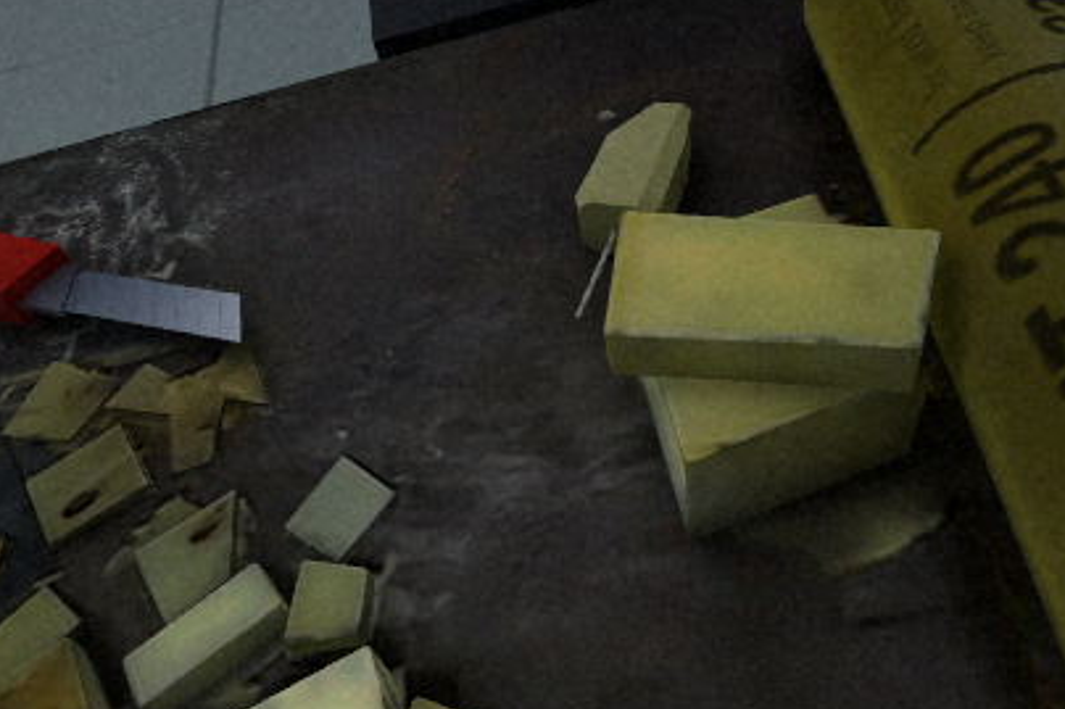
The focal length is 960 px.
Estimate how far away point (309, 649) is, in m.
0.236
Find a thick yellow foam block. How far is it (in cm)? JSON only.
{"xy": [807, 438], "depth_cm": 21.2}
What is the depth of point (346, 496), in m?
0.262
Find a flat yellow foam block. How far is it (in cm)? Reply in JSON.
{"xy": [871, 314], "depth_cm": 19.8}
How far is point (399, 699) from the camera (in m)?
0.223
